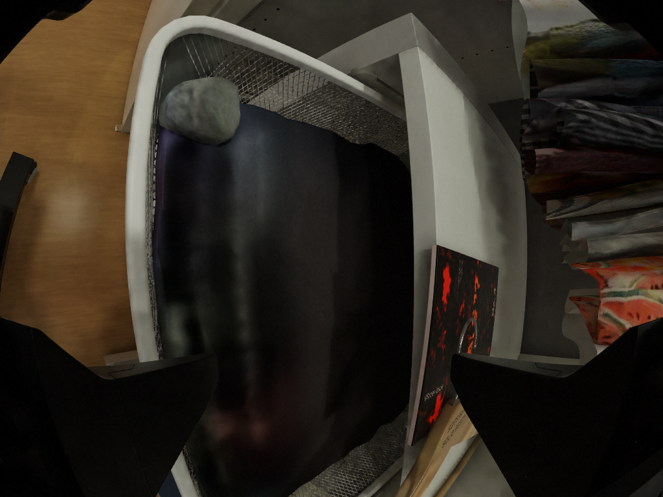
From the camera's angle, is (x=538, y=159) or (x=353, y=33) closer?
(x=538, y=159)

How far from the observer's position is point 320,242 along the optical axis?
0.913ft

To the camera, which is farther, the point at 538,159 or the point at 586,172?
the point at 586,172

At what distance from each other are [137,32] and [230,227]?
1058 mm

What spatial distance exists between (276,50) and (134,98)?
24.37 inches

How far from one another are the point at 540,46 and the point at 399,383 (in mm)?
441

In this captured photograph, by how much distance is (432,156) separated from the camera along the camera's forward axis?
195 millimetres

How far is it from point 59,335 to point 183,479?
830 mm

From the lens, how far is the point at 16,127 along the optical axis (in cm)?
45.3

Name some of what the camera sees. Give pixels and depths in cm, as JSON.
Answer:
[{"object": "drawer", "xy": [199, 44], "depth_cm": 15.3}, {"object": "shirt", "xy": [591, 248], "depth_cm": 21.9}, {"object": "wooden hanger", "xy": [425, 469], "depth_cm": 17.2}]

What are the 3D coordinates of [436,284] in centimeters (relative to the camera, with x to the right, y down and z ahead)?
(6.7, 2.3, 18.3)

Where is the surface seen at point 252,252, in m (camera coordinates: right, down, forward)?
(-0.059, 0.003, 0.218)

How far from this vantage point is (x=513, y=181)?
0.479 m

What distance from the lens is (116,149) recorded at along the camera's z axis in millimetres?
706

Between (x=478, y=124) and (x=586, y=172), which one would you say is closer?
(x=586, y=172)

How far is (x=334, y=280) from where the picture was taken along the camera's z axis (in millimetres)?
288

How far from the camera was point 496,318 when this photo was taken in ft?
1.166

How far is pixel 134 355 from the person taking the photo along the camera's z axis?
2.330 feet
